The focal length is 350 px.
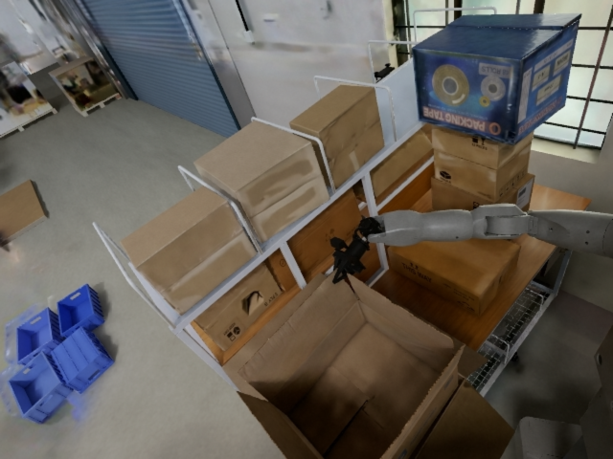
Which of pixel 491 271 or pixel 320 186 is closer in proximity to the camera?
pixel 320 186

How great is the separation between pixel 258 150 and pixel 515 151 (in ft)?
3.305

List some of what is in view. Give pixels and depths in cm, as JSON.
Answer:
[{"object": "light brown box", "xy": [452, 169], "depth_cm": 154.1}, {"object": "shelf rack", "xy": [401, 127], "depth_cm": 147.9}, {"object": "open brown carton", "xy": [369, 357], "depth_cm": 125.6}, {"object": "blue printed box", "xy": [514, 93], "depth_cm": 106.8}]

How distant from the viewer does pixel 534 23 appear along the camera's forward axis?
110.8 centimetres

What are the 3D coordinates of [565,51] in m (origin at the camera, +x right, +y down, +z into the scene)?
(0.817, -0.563, 1.108)

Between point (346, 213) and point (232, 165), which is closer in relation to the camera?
point (232, 165)

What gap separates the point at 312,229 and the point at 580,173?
4.823ft

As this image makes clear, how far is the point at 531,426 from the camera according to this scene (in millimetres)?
1699

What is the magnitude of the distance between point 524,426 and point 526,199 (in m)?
1.103

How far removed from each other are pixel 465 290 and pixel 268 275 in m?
0.790

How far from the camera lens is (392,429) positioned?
1.085 m

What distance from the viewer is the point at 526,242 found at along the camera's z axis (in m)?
1.671

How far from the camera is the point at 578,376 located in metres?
1.997

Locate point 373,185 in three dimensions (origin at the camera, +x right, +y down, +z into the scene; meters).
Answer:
(0.278, -0.182, 1.466)

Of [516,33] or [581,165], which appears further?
[581,165]

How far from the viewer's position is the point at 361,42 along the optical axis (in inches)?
90.69

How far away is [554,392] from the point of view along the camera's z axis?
77.75 inches

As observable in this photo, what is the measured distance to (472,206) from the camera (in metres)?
1.575
